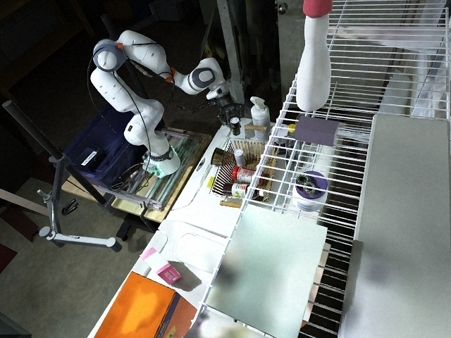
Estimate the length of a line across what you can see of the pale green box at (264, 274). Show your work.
Real size ≈ 15.5 cm
Edge pixels: (249, 325), (283, 214)
Size in the image = √((283 − 249)² + (325 − 214)²) = 116 px
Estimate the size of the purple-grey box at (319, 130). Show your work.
Real size ≈ 7.3 cm
Edge pixels: (295, 126), (336, 134)
Size in the image = √((336 − 295)² + (134 − 126)²) = 42 px
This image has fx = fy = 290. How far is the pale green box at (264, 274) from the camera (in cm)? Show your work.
Distance from the camera = focal length × real size / size in the image = 290 × 15.5 / 116 = 38.8 cm
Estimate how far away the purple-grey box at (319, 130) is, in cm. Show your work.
Distance from the camera = focal length × real size / size in the image = 290 × 7.3 / 42 = 50.4 cm
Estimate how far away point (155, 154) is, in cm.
150.3
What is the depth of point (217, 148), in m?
1.429
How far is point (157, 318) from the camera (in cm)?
80.8
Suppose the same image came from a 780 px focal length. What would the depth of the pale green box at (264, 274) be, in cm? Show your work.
Distance from the camera = focal length × real size / size in the image = 780 × 15.5 / 116 = 104.2 cm
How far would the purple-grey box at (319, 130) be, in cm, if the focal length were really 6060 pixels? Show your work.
Distance from the camera = focal length × real size / size in the image = 6060 × 7.3 / 42 = 1053.3 cm
